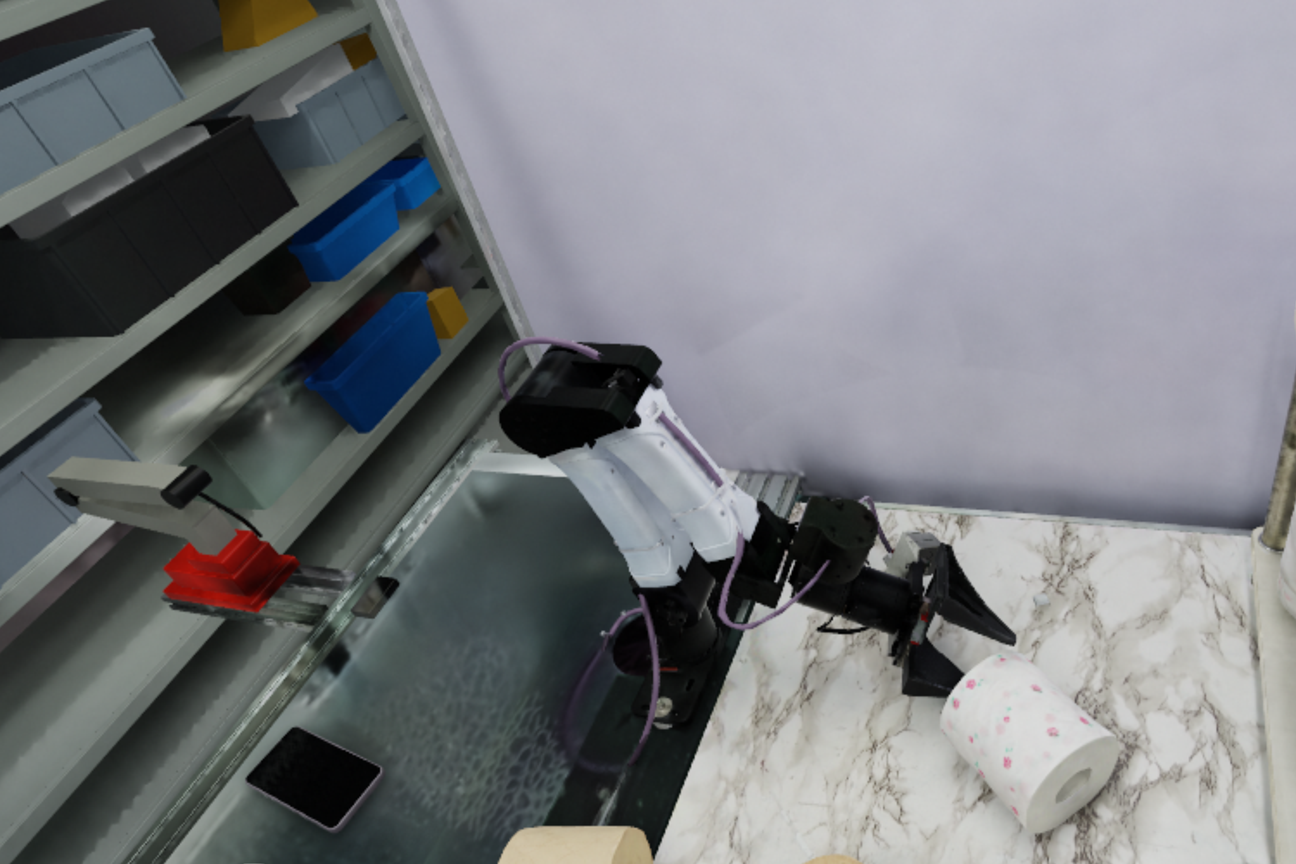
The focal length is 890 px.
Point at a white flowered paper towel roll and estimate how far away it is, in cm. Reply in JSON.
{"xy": [997, 726], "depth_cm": 77.7}
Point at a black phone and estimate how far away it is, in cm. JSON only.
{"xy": [315, 783], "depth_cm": 98.1}
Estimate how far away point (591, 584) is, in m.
1.144
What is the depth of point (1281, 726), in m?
0.755
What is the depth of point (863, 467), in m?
1.180
